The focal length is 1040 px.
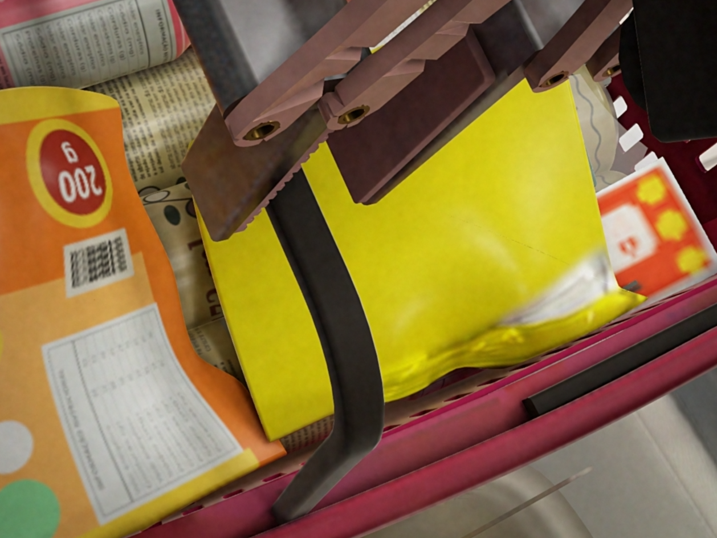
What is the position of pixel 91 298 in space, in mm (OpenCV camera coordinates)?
(-100, 11, 387)

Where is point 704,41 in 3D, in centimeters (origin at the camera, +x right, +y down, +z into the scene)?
(4.5, -3.0, 13.5)

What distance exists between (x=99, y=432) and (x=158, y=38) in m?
0.165

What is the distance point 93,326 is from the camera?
387 millimetres

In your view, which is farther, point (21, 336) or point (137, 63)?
point (137, 63)

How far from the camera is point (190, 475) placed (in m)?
0.387

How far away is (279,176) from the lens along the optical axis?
20.6 cm

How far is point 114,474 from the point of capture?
377 mm

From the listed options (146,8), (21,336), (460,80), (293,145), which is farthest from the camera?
(146,8)

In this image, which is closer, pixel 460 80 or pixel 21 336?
pixel 460 80

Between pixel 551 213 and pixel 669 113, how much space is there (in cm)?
26.6

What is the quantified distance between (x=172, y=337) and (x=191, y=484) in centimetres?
6.0

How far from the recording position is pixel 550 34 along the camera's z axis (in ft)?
0.663

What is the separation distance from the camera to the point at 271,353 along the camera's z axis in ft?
1.310

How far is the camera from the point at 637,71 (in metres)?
0.149

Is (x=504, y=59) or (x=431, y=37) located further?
(x=504, y=59)

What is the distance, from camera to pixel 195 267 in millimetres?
434

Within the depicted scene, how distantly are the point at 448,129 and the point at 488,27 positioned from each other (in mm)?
26

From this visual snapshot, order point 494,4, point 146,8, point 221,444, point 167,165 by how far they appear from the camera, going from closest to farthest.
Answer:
point 494,4 → point 221,444 → point 146,8 → point 167,165

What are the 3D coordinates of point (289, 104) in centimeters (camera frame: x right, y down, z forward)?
(-1.1, -2.5, 16.1)

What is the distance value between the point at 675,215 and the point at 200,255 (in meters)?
0.208

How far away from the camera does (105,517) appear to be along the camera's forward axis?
371 mm

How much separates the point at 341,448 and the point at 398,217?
0.530ft
